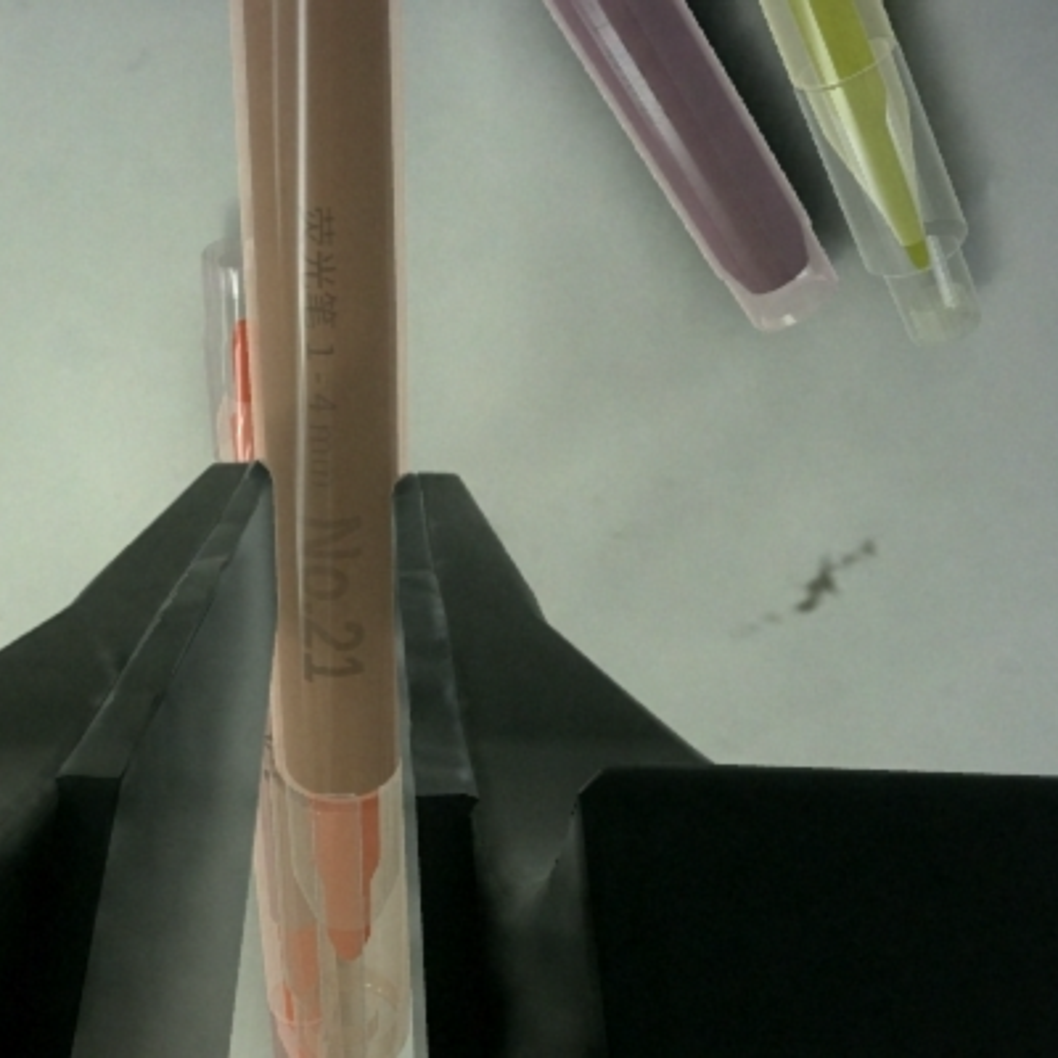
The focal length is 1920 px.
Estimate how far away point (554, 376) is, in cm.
22.2
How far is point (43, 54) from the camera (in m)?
0.214
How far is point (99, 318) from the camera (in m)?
0.232
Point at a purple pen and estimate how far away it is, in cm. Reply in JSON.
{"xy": [654, 62], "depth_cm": 18.6}
